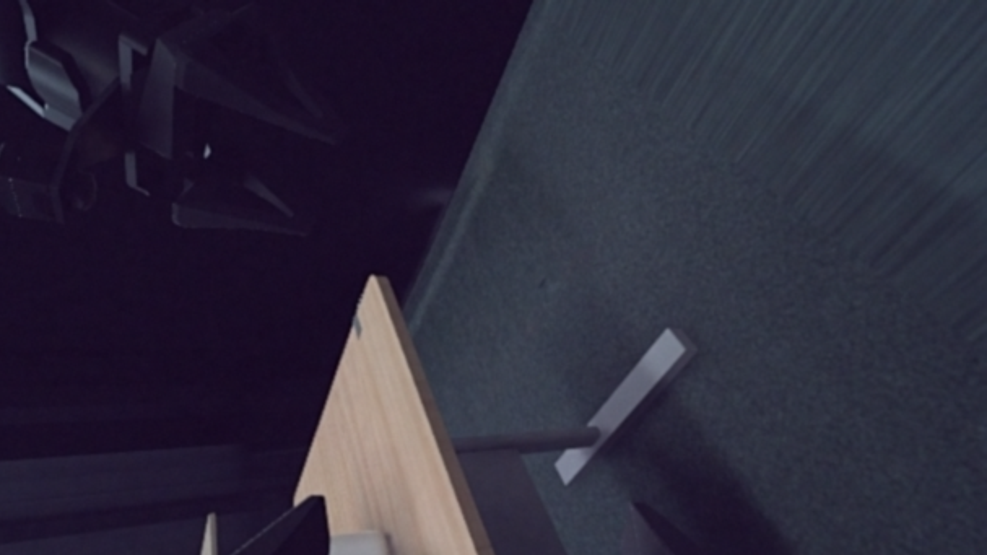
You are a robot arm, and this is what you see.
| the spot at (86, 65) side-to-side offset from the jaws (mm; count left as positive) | +198 |
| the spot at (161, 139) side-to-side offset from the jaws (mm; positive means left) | +166 |
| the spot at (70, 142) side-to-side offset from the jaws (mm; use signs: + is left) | +187 |
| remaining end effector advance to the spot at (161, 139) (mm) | 211 |
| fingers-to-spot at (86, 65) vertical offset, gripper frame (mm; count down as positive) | -89 |
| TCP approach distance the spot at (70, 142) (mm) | 172 |
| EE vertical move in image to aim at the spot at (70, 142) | up |
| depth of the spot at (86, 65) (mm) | 270 |
